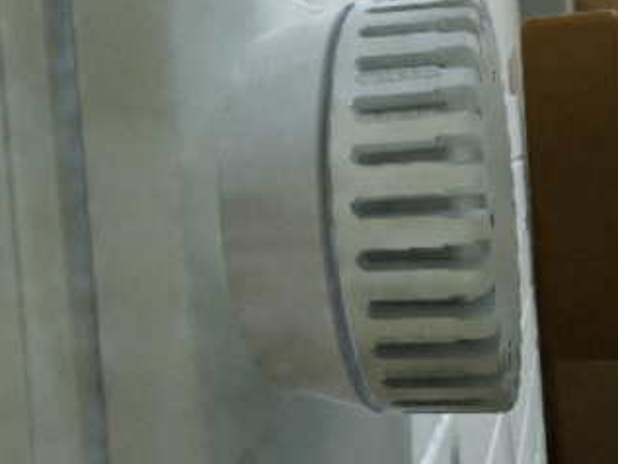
The surface at 309,234 and the surface at 406,367: distance (centimetres)? Just the number.
Answer: 2.1
distance the surface at 496,215 and the surface at 429,229
Answer in centimetres. Just the number.
Answer: 1.5
Give me the depth of the surface at 496,215. Answer in centimetres. Just the number.
Answer: 11.5
